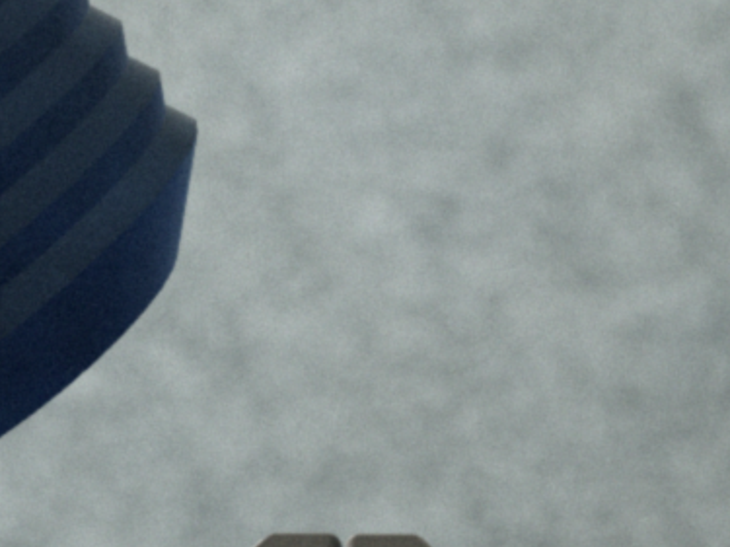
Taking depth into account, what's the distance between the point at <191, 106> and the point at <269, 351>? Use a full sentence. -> As the crow flies, the point at <191, 106> to the point at <269, 351> is 21cm.
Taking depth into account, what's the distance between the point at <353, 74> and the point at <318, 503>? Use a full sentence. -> As the crow flies, the point at <353, 74> to the point at <318, 503> is 37cm.
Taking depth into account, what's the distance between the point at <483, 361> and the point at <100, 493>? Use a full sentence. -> As the crow flies, the point at <483, 361> to the point at <100, 493> is 33cm.
